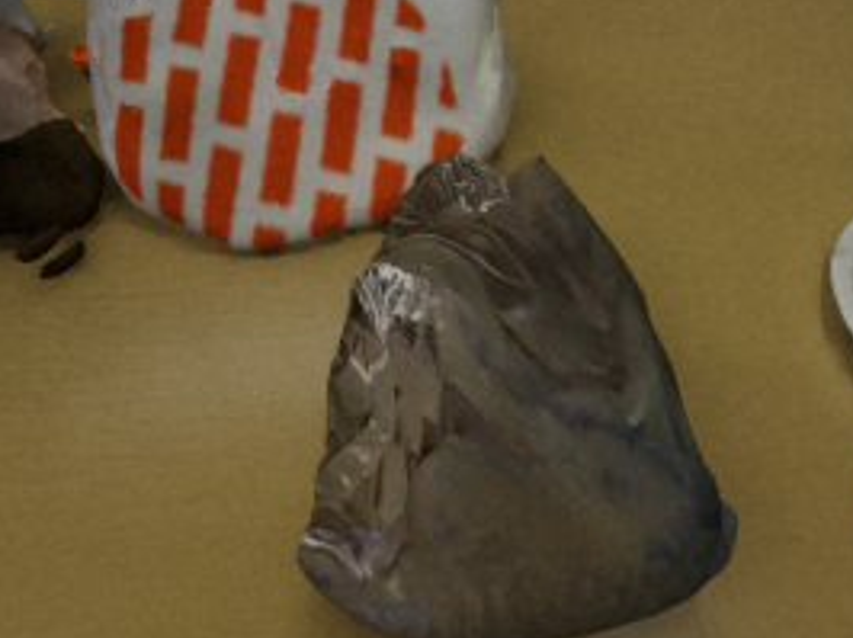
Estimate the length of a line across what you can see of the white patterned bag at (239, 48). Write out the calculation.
Physical size ≈ 30.5 cm
Edges: (90, 52), (506, 43)
Apparent size = √((506 - 90)² + (52 - 43)²) = 416 px
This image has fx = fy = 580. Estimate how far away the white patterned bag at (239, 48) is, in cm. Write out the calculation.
Distance = focal length · physical size / apparent size = 580 · 30.5 / 416 = 42.5 cm
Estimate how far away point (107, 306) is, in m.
0.377
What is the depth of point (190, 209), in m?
0.404
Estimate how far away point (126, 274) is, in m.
0.397
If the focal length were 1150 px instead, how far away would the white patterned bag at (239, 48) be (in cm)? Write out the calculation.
Distance = focal length · physical size / apparent size = 1150 · 30.5 / 416 = 84.3 cm
